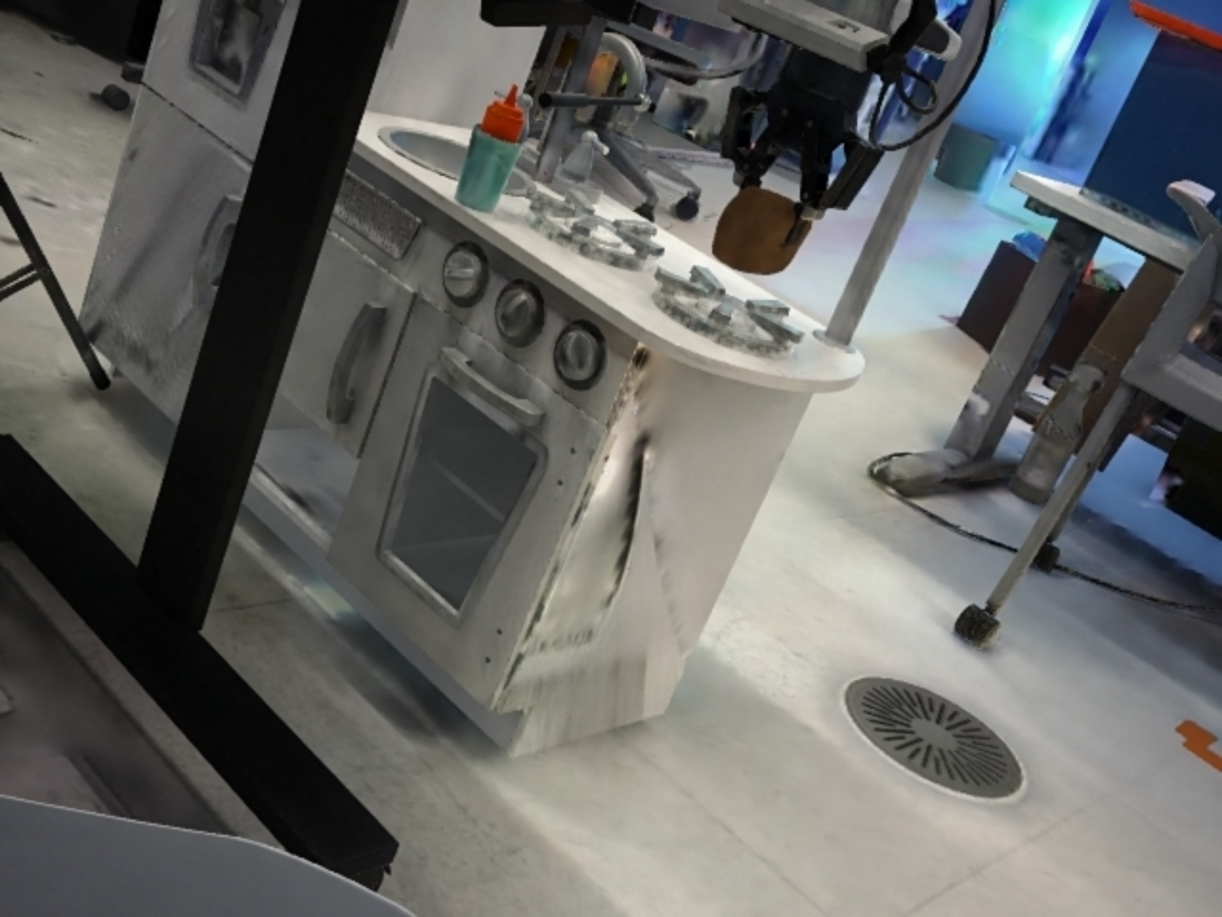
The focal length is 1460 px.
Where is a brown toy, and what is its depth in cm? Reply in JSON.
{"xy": [762, 228], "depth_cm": 119.4}
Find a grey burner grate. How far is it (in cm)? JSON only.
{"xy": [550, 214], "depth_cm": 138.3}
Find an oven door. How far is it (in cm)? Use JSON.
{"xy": [459, 566], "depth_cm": 133.2}
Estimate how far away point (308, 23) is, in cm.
102.7
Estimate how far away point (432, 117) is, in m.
1.57
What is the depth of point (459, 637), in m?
1.32
